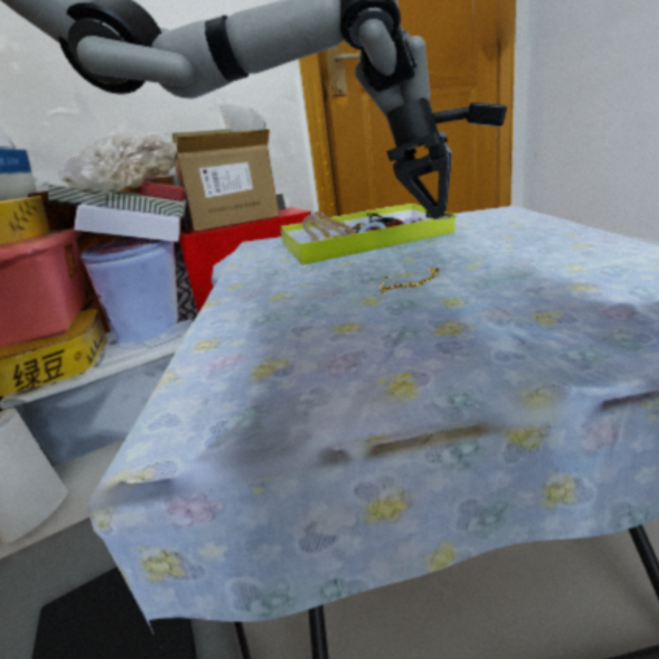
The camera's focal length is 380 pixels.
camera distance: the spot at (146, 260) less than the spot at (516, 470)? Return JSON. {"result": false}
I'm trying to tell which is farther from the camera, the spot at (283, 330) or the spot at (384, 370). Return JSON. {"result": "spot at (283, 330)"}
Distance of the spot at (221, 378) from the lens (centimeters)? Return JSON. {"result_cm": 33.1}
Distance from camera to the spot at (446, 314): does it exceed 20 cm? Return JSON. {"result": true}
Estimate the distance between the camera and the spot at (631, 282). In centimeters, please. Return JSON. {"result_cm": 37.8}
